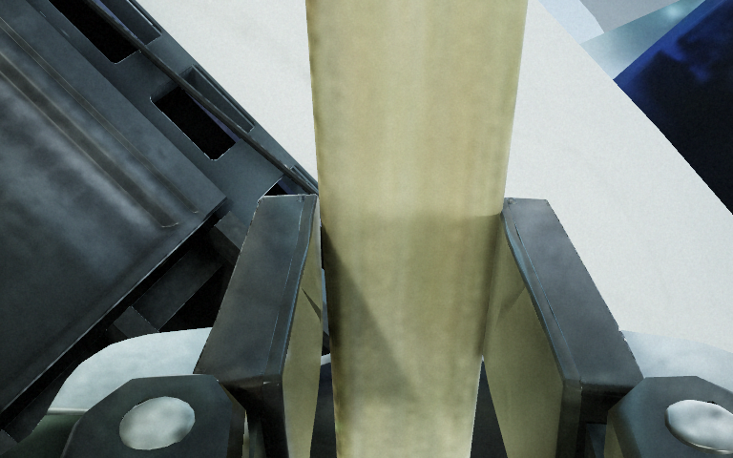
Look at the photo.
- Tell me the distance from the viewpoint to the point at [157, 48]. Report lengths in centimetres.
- I'd say 33.0 cm.
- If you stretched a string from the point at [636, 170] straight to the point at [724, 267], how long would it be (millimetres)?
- My estimate is 109 mm.
